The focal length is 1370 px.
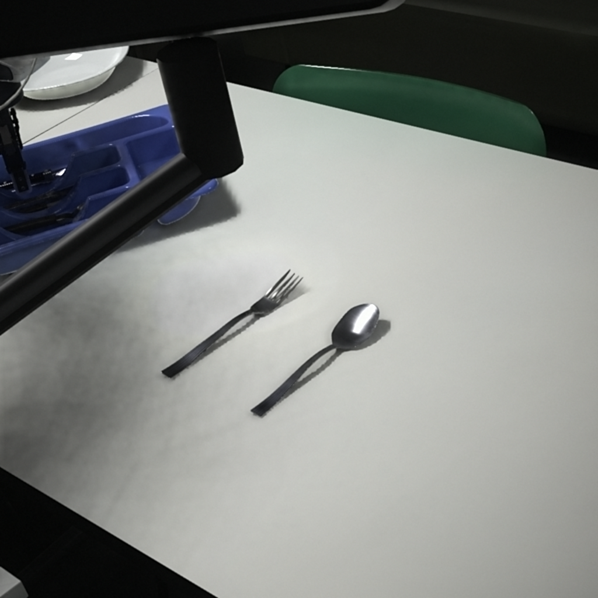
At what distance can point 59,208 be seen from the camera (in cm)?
178.5

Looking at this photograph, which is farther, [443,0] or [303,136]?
[443,0]

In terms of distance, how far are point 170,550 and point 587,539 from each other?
0.363 meters

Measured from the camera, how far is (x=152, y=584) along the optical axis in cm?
225.1

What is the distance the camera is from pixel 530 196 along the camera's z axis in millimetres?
1608

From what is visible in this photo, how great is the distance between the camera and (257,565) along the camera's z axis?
1.178 meters

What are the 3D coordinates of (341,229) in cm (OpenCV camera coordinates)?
(5.1, -8.2, 162.6)

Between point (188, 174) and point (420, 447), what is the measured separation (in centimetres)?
77.3

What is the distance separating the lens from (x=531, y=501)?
1180 mm

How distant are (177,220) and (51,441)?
0.428 meters

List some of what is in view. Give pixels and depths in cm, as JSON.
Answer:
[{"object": "silver cutlery", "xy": [358, 319], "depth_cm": 144.3}]

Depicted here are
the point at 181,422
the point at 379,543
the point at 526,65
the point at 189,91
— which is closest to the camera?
the point at 189,91

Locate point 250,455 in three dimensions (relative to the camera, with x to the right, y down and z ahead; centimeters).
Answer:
(-4.6, 14.9, 130.4)

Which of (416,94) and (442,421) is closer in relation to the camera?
(442,421)

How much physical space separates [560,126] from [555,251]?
1520 millimetres

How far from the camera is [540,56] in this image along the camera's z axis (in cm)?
289.4

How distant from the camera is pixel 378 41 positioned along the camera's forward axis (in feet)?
10.570

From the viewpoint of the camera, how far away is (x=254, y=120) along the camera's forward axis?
192.6 cm
